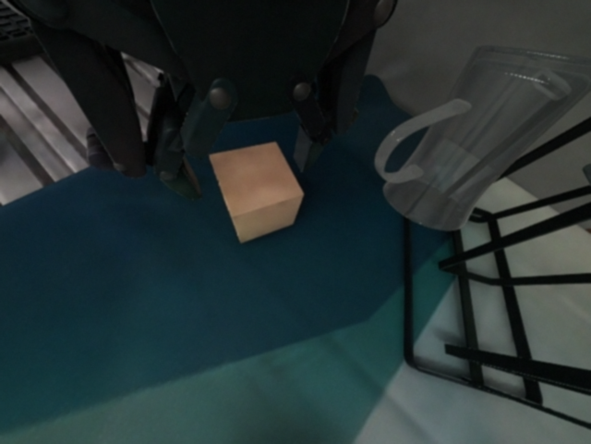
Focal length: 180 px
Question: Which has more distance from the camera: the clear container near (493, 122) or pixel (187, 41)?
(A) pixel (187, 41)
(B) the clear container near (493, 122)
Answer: B

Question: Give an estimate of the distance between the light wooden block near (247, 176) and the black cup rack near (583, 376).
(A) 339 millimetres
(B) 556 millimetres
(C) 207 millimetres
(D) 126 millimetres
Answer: C

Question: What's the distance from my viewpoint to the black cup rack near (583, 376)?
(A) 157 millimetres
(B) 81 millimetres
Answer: B

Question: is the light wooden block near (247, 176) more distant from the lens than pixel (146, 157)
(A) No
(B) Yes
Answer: B

